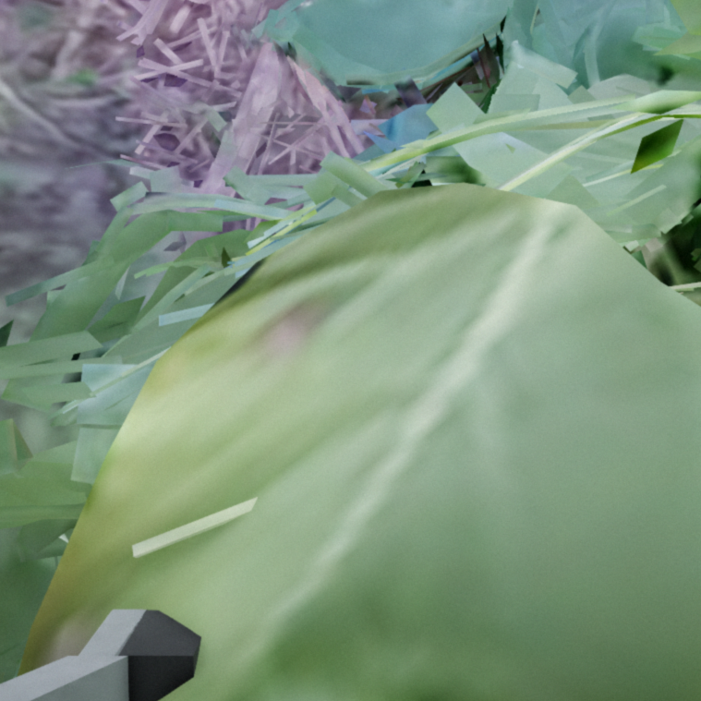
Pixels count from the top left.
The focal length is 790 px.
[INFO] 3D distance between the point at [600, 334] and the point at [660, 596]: 1.6 inches
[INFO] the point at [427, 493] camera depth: 4.0 inches
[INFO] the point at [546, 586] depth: 3.1 inches
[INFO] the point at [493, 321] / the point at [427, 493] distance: 1.3 inches
